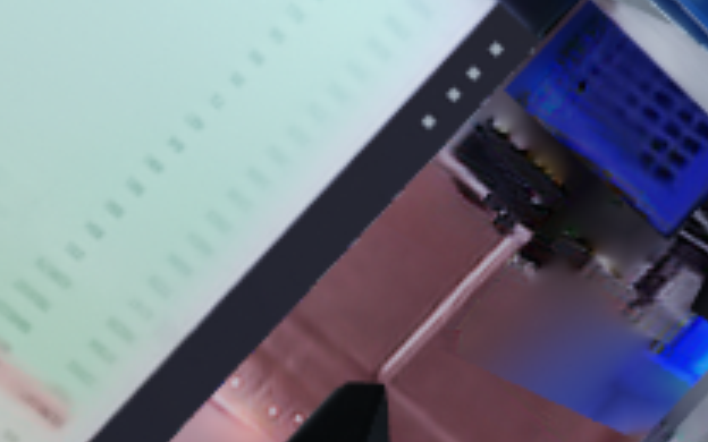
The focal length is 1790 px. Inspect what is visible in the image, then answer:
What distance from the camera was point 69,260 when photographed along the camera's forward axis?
2.279ft

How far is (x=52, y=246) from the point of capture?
693 mm

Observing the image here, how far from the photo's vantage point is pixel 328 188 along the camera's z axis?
694 mm

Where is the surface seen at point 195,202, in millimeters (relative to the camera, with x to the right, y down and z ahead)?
(-60, -7, 693)

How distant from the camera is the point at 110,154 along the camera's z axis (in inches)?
27.10

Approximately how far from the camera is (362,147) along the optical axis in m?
0.692

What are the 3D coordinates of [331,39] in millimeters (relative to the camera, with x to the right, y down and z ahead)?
(-8, -70, 684)

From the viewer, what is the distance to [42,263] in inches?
27.34

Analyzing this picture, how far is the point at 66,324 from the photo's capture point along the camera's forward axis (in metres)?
0.699

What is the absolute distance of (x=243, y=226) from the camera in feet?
2.281

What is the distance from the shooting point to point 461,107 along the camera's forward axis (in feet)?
2.267

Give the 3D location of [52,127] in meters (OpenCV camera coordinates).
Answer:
(-0.113, -0.035, 0.686)
